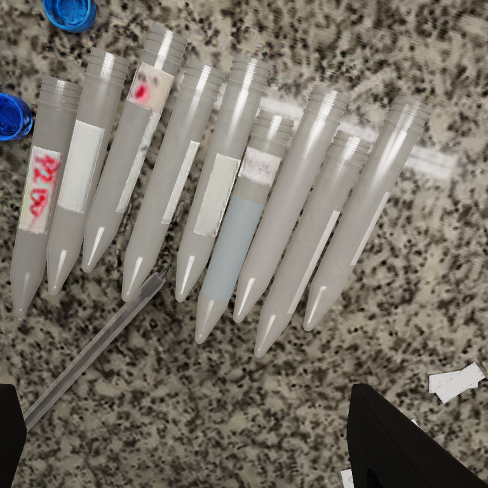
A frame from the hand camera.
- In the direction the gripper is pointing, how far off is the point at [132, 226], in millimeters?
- 142mm.
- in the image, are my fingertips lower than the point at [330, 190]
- Yes.
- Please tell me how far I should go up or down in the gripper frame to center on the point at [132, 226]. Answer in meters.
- Down: 0.020m.
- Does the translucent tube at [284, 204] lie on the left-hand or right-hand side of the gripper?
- Right.
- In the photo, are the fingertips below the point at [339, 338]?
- Yes.
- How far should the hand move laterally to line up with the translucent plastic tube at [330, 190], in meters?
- Right: 0.051m.
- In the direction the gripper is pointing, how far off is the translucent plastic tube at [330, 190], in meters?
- 0.128m.
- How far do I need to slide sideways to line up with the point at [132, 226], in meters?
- Left: 0.044m.
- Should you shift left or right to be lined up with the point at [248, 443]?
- Right.
